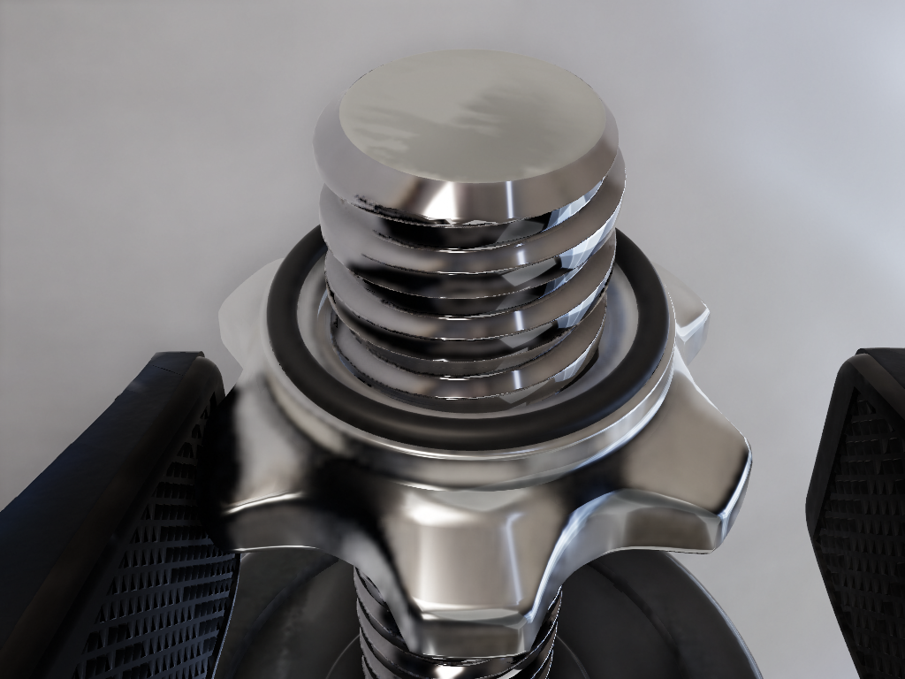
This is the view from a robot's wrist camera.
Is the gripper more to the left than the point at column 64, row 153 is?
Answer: no
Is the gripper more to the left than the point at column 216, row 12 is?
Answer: no
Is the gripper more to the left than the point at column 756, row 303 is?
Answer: yes
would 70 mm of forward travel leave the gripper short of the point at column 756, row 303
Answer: yes
